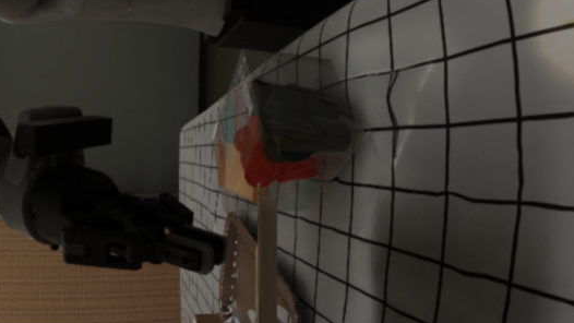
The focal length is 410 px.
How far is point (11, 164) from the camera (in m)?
0.319
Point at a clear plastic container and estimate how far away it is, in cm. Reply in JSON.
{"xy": [322, 109], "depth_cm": 27.0}
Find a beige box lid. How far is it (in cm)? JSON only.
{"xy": [268, 253], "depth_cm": 14.2}
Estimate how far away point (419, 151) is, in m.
0.222
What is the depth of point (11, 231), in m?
1.414
